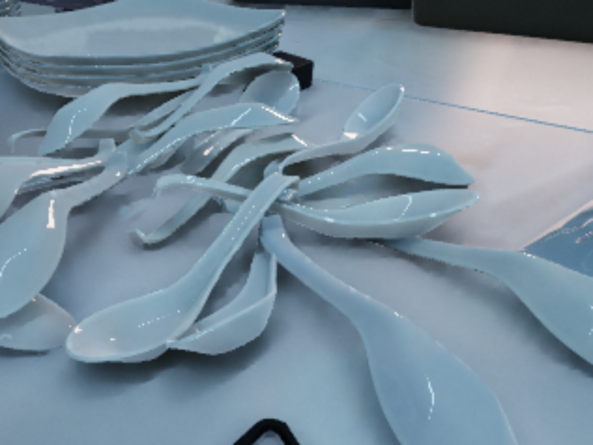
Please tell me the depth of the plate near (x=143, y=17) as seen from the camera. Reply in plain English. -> From the lens, the plate near (x=143, y=17) is about 67.0 centimetres away.
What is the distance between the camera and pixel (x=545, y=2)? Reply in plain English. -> The camera is separated from pixel (x=545, y=2) by 69.8 centimetres.
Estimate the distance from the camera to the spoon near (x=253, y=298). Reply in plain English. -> The spoon near (x=253, y=298) appears at a camera distance of 28.0 centimetres.
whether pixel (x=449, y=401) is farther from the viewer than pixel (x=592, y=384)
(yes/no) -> no
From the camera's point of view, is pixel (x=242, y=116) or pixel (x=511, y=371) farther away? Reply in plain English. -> In this photo, of pixel (x=511, y=371) and pixel (x=242, y=116), the more distant one is pixel (x=242, y=116).
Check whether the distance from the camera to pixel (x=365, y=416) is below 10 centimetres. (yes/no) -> no
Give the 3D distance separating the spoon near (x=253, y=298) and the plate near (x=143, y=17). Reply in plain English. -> The direct distance between the spoon near (x=253, y=298) and the plate near (x=143, y=17) works out to 49.7 centimetres.
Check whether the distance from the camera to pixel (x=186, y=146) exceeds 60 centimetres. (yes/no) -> no
